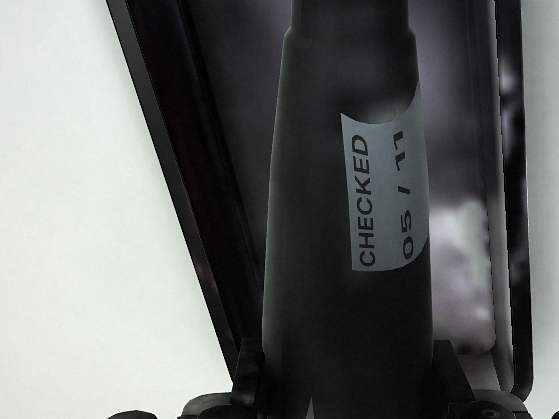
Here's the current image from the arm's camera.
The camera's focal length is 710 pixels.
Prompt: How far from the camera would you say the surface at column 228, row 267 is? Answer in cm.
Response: 27.6 cm

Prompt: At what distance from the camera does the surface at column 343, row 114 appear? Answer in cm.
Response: 14.4 cm

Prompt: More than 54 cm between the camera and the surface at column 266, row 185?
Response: no

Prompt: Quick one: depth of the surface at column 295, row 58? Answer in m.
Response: 0.146 m

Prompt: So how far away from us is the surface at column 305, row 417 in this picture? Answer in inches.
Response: 7.1 in

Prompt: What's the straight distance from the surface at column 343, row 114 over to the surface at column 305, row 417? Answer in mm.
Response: 80 mm

